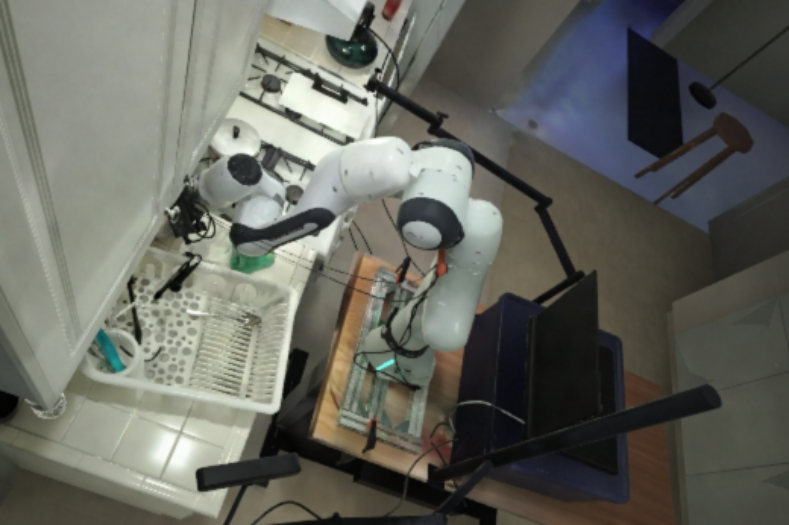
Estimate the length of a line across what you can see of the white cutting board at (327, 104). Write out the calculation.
Physical size ≈ 29.3 cm
Endpoints: (286, 85), (365, 121)
Size in the image = √((365 - 286)² + (121 - 85)²) = 87 px
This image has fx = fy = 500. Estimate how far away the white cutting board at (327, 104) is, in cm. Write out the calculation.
Distance = focal length × physical size / size in the image = 500 × 29.3 / 87 = 168.4 cm
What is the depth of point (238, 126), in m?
1.466
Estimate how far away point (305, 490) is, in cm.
210.9
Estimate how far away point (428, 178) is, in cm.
84.0
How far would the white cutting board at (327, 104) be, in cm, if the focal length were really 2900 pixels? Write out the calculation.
Distance = focal length × physical size / size in the image = 2900 × 29.3 / 87 = 976.7 cm
